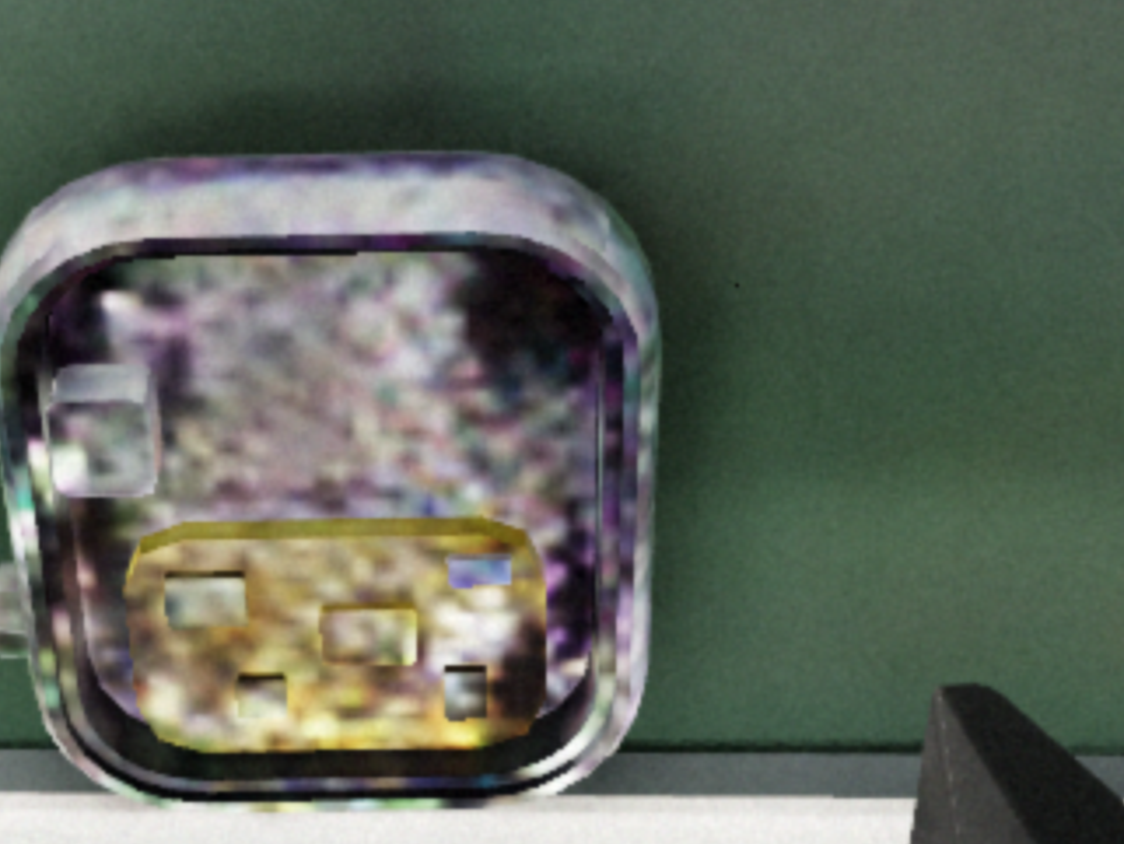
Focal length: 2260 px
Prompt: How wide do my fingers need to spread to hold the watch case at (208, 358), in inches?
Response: 1.5

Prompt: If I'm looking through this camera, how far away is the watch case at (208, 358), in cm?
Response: 13.4

